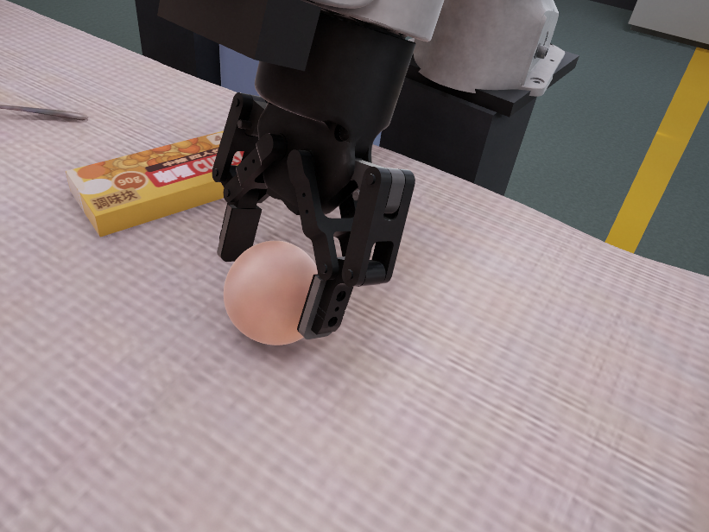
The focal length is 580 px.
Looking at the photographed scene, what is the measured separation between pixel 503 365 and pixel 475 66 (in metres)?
0.397

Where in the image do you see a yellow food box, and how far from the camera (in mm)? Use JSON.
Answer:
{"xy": [135, 180], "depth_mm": 448}

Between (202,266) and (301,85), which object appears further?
(202,266)

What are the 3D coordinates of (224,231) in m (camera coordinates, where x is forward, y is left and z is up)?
(0.364, 0.083, 0.022)

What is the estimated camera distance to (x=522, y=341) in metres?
0.391

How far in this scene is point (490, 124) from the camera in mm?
656

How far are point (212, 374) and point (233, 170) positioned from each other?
0.422 feet

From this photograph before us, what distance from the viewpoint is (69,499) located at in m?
0.278

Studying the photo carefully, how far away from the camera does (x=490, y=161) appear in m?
0.718

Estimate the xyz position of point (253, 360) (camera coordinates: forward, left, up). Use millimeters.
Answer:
(354, 63, -58)

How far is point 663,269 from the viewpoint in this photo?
466 mm

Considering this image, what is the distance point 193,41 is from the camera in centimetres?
88.7

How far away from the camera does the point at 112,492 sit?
0.283 meters

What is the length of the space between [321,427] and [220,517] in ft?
0.237

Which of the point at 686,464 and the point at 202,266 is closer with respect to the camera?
the point at 686,464

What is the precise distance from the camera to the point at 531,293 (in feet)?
1.406

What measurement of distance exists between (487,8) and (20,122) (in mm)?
484
